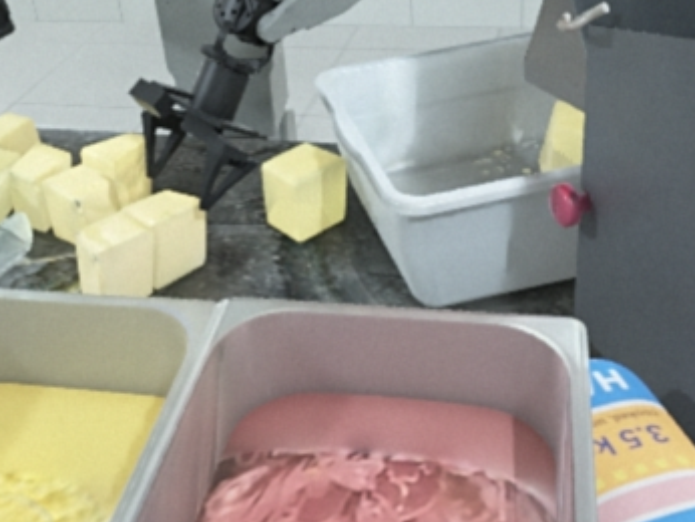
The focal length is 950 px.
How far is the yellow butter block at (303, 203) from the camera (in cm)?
116.8
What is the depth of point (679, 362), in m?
0.773
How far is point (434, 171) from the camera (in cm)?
124.4
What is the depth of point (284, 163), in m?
1.141
